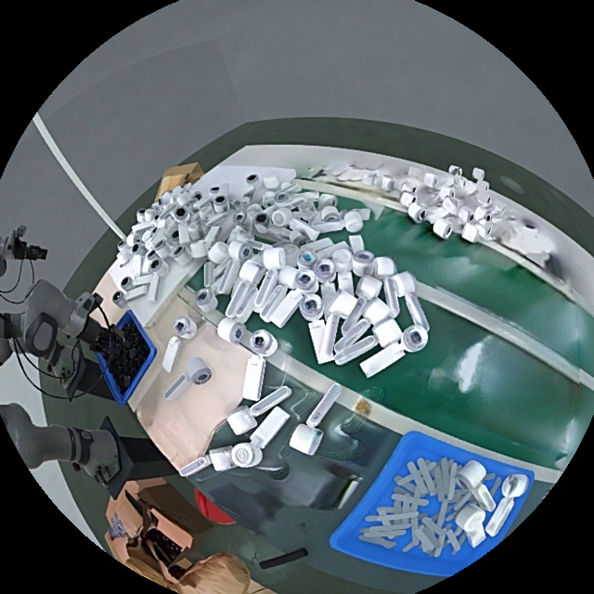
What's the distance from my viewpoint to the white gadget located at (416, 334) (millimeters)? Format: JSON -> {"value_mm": 435}
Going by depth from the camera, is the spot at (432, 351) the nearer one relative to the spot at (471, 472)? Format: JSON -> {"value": false}
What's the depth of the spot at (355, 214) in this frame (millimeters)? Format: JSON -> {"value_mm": 656}
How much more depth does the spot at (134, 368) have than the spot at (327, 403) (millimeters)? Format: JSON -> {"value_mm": 135}
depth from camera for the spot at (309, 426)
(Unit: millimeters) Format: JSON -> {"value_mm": 408}
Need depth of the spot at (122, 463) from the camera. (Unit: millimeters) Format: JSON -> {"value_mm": 400}
